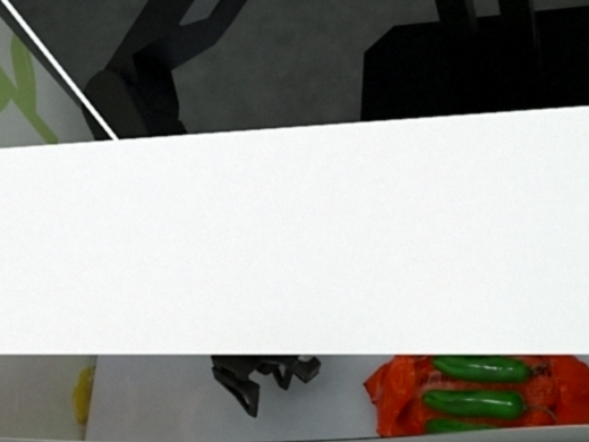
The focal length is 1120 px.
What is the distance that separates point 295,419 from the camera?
1598 mm

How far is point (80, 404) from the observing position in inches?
66.03

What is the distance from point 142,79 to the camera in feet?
4.829

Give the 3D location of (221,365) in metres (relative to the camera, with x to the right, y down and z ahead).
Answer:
(-0.093, 0.183, 1.420)

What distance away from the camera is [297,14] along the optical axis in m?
2.832

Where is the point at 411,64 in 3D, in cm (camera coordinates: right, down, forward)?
(24.4, -32.9, 238.0)

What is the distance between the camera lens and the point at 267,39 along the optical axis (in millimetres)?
2823

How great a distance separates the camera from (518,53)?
1901 mm

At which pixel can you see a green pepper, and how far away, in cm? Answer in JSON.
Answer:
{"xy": [484, 405], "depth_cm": 150.0}

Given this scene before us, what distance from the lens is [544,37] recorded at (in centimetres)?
232.5

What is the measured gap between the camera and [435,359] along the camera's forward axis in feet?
5.103
